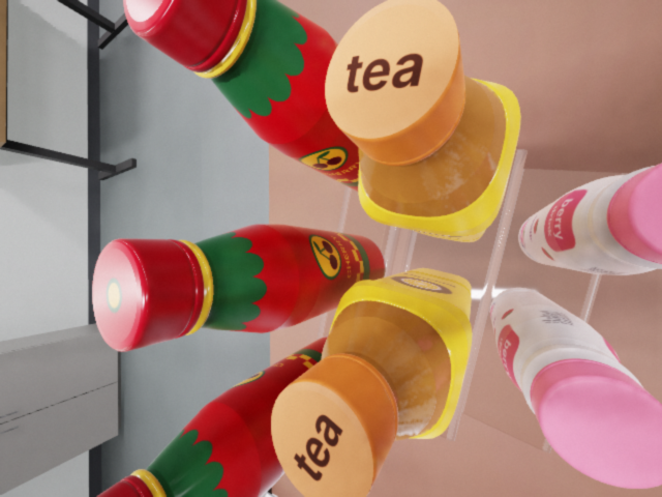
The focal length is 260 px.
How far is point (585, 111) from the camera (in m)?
0.27
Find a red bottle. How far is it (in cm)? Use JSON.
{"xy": [276, 294], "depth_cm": 11.0}
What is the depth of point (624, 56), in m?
0.26
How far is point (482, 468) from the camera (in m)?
0.31
